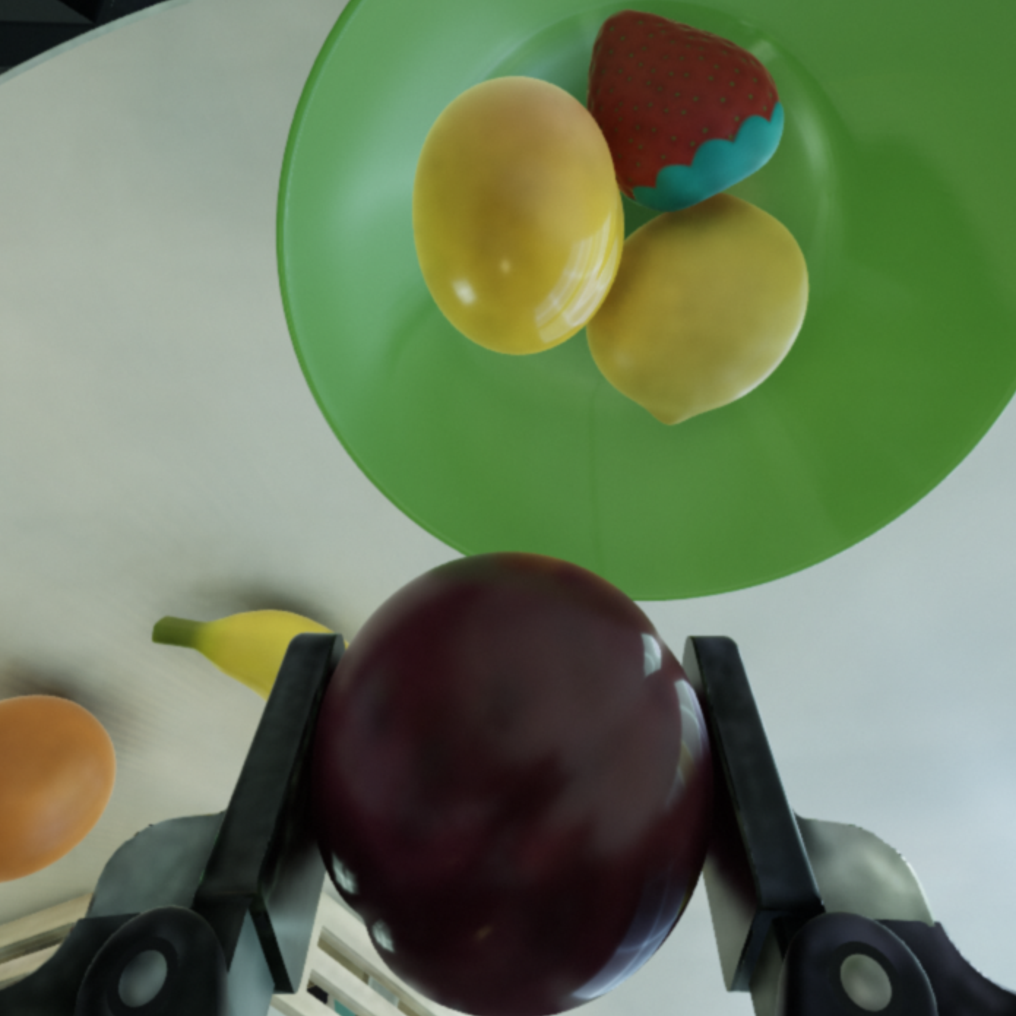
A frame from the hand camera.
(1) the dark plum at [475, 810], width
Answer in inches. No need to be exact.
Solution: Roughly 2 inches.
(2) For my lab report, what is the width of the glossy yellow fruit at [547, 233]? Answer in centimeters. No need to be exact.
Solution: Around 5 centimeters across.
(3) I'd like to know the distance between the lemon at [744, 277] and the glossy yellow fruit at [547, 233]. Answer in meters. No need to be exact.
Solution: About 0.05 meters.
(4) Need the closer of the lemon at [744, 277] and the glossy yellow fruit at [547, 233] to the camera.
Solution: Looks like the glossy yellow fruit.
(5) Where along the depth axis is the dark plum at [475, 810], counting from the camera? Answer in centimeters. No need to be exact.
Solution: It's 7 centimeters away.
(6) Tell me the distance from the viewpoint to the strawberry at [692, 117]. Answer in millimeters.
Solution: Its depth is about 161 millimeters.
